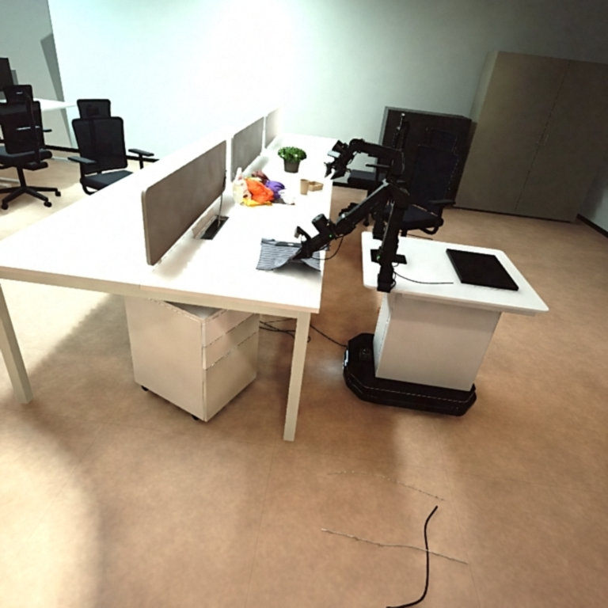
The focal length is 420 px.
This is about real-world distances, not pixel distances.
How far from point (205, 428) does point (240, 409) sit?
0.669 ft

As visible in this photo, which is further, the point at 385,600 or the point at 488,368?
the point at 488,368

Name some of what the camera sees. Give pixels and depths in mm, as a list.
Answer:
- plant (288, 159): 3346 mm
- laptop (478, 270): 2009 mm
- chair (409, 225): 3453 mm

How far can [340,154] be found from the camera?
2078 millimetres

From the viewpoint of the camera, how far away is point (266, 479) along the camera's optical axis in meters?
1.78

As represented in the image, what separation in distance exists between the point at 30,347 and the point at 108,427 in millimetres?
832

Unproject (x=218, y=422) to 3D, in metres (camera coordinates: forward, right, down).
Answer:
(2.026, -0.415, 0.577)

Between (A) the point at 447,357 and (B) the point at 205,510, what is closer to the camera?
(B) the point at 205,510

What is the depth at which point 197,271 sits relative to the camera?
174.9cm

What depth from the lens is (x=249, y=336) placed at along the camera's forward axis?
2.05 m

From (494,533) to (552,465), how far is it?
568mm

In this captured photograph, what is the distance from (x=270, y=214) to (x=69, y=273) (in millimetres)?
1197

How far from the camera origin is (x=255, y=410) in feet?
6.95

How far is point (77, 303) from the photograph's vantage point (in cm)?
278.7

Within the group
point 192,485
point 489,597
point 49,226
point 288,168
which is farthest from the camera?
point 288,168

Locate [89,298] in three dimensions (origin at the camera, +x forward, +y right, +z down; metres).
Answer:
(2.862, -1.476, -0.041)

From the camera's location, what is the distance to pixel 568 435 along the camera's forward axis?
2199 millimetres

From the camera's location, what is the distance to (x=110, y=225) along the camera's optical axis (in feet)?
6.82
